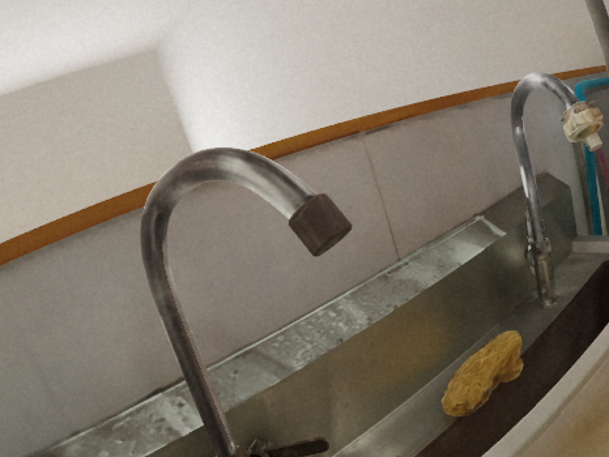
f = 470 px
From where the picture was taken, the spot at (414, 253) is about 56.1 centimetres away.
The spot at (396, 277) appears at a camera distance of 52.4 centimetres.
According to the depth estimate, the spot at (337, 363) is 43.9 centimetres from the camera.
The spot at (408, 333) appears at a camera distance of 49.6 centimetres.
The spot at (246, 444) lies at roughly 38.0 centimetres from the camera.
